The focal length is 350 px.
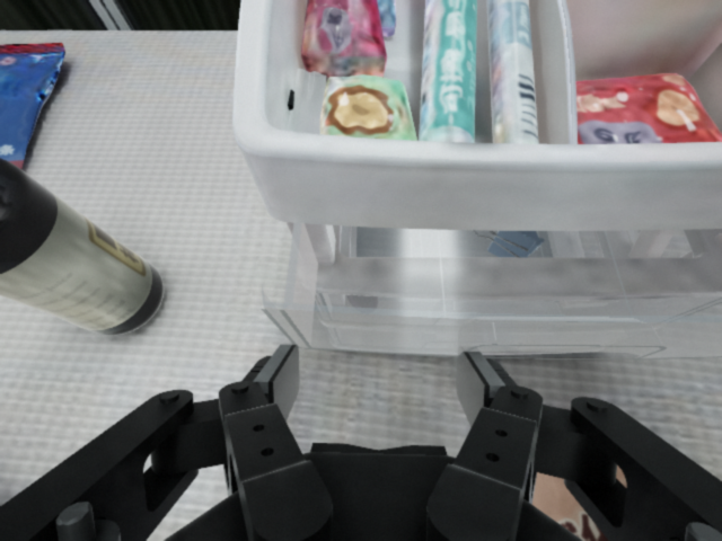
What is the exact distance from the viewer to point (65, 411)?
0.271 metres

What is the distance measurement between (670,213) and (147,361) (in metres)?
0.331

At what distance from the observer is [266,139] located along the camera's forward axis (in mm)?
89

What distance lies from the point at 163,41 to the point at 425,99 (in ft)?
1.704

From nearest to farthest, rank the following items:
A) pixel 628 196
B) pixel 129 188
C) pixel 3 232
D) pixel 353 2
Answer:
pixel 628 196 → pixel 353 2 → pixel 3 232 → pixel 129 188

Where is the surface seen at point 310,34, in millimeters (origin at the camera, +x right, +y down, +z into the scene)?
(-18, -83, 124)

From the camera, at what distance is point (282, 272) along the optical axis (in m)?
0.314

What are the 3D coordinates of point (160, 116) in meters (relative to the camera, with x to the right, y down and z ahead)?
(-0.228, -0.175, 0.403)

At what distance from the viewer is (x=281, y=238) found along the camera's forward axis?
0.329 meters

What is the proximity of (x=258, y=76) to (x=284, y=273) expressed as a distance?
23.3 centimetres

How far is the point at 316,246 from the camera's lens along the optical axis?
0.152 metres

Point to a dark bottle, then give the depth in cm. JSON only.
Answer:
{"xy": [129, 292], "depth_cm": 26.2}

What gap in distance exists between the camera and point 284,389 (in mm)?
127

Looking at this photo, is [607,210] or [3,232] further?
[3,232]

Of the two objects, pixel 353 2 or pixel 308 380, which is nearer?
pixel 353 2

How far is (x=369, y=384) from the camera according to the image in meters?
0.270

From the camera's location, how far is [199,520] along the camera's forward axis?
62 millimetres

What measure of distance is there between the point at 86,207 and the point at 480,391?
1.329ft
